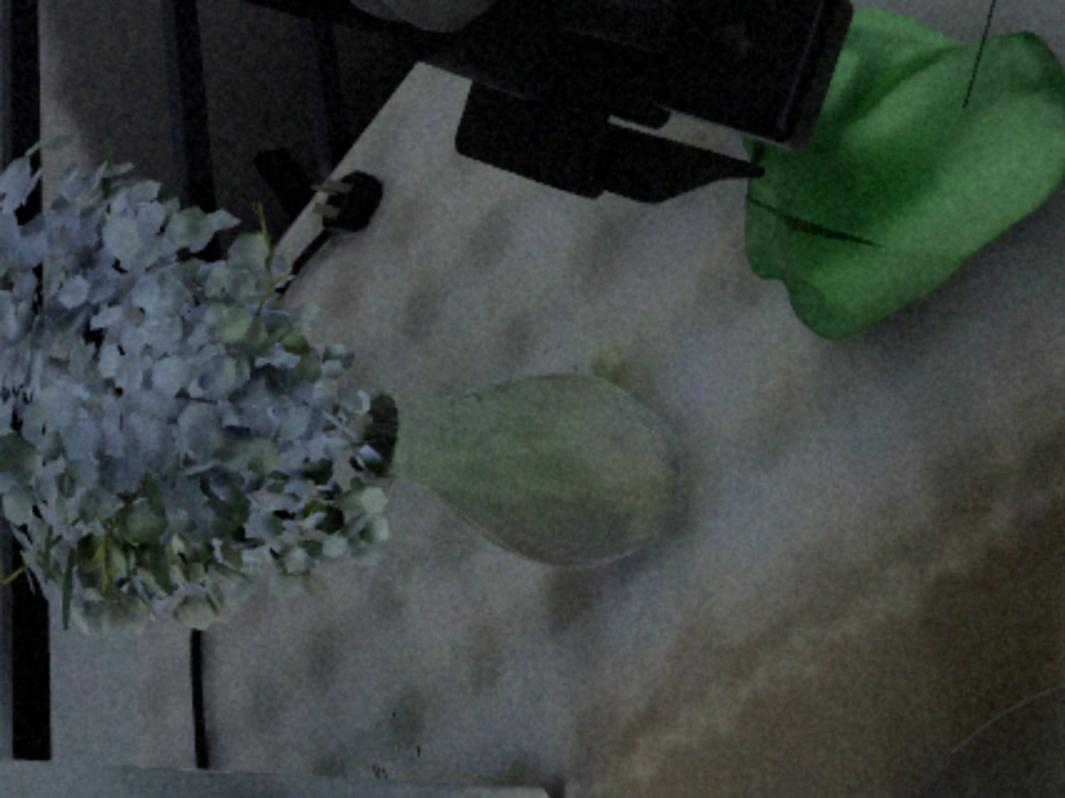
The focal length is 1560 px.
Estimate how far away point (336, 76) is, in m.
1.854
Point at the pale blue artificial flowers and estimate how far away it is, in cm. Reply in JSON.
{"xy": [213, 429], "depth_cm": 47.5}
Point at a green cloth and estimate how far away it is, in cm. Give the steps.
Pixel: (883, 201)
Endpoints: (767, 279), (1027, 32)
Apparent size = sqrt((1027 - 767)^2 + (279 - 32)^2) = 359 px
Physical size: about 13.1 cm
Depth = focal length * physical size / apparent size = 1560 * 13.1 / 359 = 56.9 cm
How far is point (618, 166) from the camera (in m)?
0.490
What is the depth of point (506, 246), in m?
0.836
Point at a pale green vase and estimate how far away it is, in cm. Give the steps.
Pixel: (508, 471)
Endpoints: (416, 485), (677, 459)
Apparent size = sqrt((677 - 416)^2 + (485 - 459)^2) = 262 px
Physical size: about 11.6 cm
Depth = focal length * physical size / apparent size = 1560 * 11.6 / 262 = 69.1 cm
